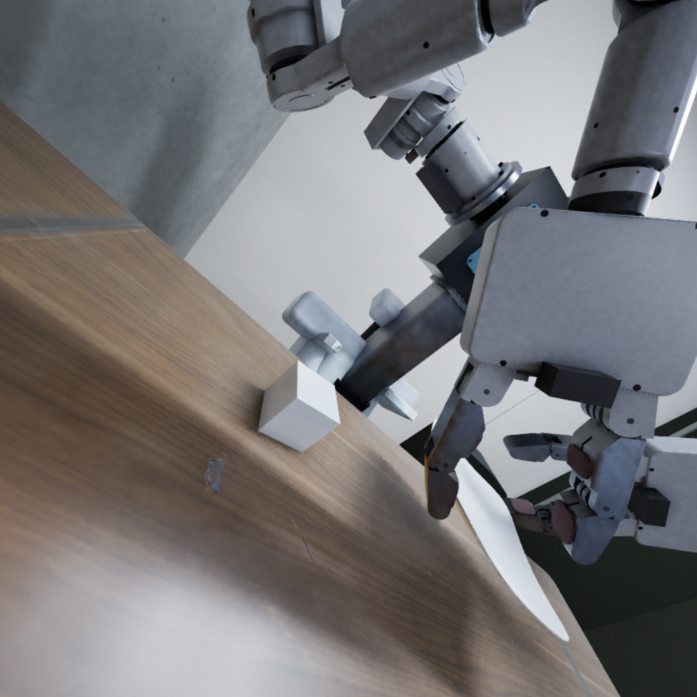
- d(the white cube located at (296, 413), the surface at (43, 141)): 48.8 cm
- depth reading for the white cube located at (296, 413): 28.8 cm
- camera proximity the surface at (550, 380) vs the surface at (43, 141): The surface at (550, 380)
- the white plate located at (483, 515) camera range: 39.7 cm
